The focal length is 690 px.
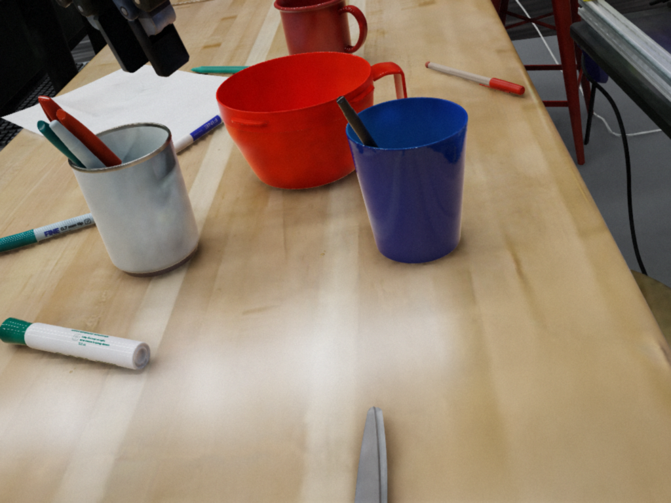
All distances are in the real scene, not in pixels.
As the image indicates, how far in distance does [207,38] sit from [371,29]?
0.839 ft

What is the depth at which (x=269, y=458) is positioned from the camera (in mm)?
368

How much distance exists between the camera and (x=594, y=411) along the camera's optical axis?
1.185ft

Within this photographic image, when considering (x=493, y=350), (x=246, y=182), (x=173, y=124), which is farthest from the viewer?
(x=173, y=124)

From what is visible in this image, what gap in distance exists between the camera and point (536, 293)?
1.462 feet

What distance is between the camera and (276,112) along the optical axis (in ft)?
1.787

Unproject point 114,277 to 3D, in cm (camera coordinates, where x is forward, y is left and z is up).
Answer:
(53.7, 17.1, -2.0)

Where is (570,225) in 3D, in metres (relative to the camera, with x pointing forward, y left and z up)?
(0.502, -0.170, 0.019)

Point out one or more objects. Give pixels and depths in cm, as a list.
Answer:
- blue cup (411, 214): 46.2 cm
- black pen (362, 130): 43.1 cm
- large bright red cup (295, 131): 55.4 cm
- white green pen (78, 223): 60.4 cm

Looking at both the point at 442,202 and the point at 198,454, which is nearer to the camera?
the point at 198,454

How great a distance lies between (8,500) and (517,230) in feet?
1.207

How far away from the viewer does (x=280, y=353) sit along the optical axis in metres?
0.435

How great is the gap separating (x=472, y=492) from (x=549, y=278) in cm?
17.4

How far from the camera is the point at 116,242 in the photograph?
1.667ft

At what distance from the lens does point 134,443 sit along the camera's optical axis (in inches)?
15.40

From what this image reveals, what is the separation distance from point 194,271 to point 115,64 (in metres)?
0.596

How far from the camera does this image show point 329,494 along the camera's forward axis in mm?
343

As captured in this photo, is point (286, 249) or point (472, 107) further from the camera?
point (472, 107)
